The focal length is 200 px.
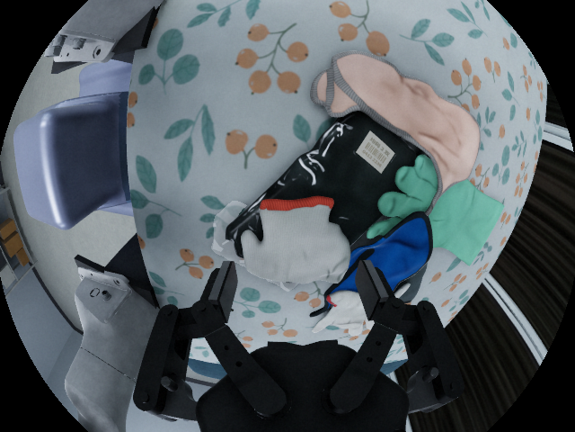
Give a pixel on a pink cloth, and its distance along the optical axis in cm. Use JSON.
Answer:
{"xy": [376, 89], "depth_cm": 14.8}

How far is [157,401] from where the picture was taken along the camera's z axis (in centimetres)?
4.2

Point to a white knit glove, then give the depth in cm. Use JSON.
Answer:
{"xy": [305, 233], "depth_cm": 19.6}

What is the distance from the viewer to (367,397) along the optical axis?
0.050 m

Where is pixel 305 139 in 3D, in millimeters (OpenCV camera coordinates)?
(17, -70, 177)

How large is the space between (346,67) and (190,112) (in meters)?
0.148

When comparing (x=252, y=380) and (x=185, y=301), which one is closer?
(x=252, y=380)

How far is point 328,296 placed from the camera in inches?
10.16

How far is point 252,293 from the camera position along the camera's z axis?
0.267m

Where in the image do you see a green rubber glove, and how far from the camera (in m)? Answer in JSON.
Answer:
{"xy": [475, 211], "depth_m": 0.211}

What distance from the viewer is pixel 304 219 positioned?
0.620ft

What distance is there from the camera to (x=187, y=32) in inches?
4.72

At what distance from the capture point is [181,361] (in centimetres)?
7.2

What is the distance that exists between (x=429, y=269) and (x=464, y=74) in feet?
0.949

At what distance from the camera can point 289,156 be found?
18.4 cm

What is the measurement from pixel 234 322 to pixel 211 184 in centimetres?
23.8

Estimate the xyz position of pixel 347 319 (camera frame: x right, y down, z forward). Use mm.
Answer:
(99, 170, 295)

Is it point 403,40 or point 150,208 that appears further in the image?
point 150,208

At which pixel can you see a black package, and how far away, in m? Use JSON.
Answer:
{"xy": [346, 175], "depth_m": 0.181}

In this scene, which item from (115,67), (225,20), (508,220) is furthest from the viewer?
(115,67)

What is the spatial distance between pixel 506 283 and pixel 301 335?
888 mm
